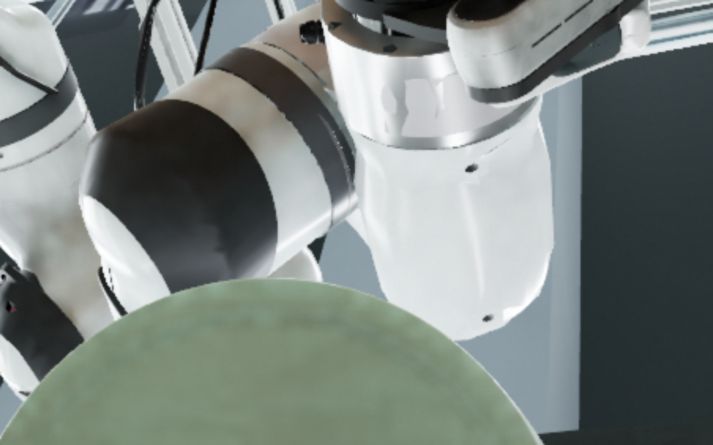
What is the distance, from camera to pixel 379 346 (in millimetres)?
126

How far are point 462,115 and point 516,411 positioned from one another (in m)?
0.417

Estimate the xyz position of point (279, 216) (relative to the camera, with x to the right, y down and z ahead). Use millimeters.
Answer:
(-34, -2, 599)

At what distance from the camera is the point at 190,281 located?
23.11 inches

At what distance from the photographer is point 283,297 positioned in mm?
127

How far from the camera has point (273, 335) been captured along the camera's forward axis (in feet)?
0.416

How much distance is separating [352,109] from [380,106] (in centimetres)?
1.9

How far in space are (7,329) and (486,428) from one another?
2.821 feet

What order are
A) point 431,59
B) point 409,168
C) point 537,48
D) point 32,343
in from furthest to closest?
point 32,343, point 409,168, point 431,59, point 537,48

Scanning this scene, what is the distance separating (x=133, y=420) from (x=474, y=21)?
336 millimetres

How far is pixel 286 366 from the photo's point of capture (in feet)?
0.413

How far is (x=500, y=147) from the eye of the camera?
55.5 cm

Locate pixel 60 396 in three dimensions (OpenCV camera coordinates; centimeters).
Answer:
(-2.7, 1.6, 12.6)

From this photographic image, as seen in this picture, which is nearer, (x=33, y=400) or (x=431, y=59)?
(x=33, y=400)

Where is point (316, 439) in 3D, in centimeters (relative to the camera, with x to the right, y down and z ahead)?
(-0.4, 2.0, 12.4)

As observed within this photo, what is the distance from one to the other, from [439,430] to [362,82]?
421 mm

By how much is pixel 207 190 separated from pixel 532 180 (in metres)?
0.139

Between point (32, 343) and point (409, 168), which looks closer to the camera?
point (409, 168)

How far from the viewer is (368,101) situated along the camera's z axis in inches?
21.34

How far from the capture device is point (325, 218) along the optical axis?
0.627 m

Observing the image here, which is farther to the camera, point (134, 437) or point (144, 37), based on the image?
point (144, 37)

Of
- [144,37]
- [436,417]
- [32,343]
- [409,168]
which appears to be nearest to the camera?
[436,417]

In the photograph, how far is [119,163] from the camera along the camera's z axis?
0.584m
